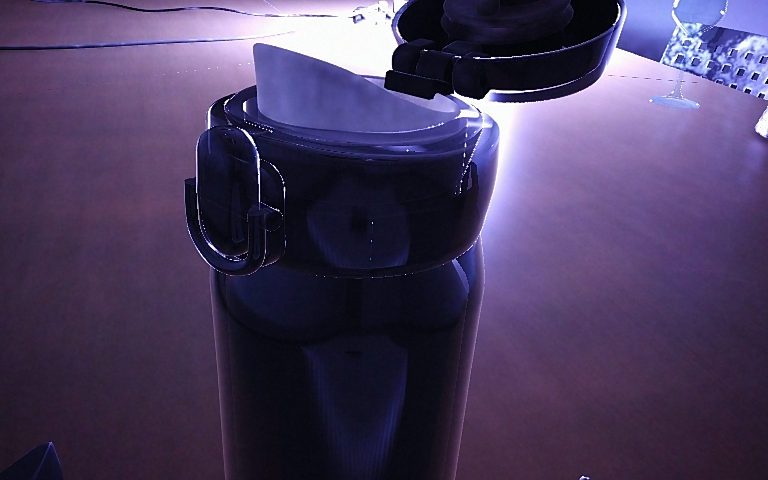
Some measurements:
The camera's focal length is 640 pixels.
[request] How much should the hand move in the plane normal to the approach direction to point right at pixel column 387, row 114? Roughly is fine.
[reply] 1 centimeter right and 5 centimeters up.
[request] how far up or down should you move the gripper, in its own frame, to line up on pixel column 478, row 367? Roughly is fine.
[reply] 16 centimeters down.
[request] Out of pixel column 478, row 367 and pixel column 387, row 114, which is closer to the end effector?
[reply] Pixel column 387, row 114.
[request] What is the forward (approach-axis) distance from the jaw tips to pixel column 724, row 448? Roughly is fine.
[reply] 18 centimeters.
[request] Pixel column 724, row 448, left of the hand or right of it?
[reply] Right.
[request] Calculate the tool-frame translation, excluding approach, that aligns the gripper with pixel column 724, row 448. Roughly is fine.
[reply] 19 centimeters right and 17 centimeters down.
